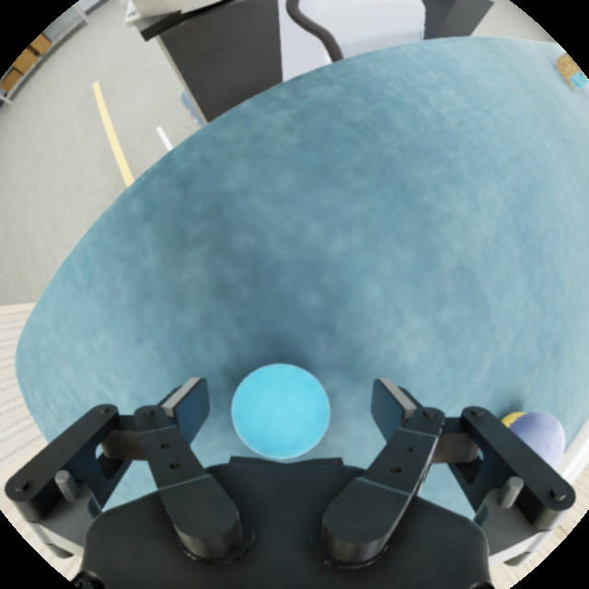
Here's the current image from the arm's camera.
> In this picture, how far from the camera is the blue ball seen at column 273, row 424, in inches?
About 3.7 inches.
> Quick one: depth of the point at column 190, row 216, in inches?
About 5.5 inches.
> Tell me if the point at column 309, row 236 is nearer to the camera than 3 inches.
No.
